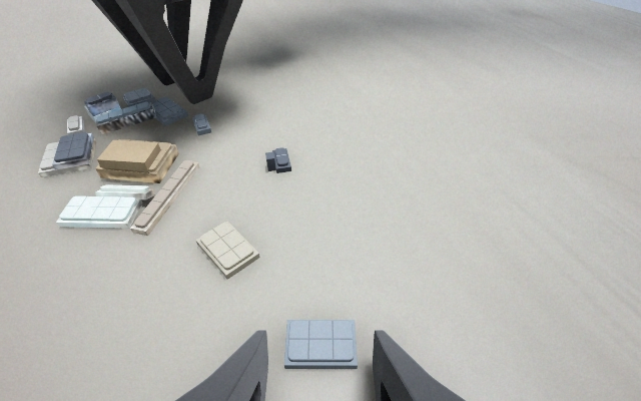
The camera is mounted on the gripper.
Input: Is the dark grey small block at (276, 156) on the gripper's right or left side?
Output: Left
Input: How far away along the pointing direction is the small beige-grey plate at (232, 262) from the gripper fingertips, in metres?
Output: Roughly 0.036 metres
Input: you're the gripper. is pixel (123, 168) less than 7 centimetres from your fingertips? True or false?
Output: False
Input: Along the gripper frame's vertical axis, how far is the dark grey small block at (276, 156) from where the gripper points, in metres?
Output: Up: 0.037 metres
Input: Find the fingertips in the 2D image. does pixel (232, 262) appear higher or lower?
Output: Higher
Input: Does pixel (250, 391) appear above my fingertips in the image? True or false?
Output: False
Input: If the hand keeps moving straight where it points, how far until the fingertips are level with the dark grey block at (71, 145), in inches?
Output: Roughly 3.9 inches
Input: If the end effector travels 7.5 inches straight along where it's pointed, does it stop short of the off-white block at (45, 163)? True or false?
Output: False
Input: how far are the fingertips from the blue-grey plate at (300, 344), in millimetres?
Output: Roughly 10 millimetres
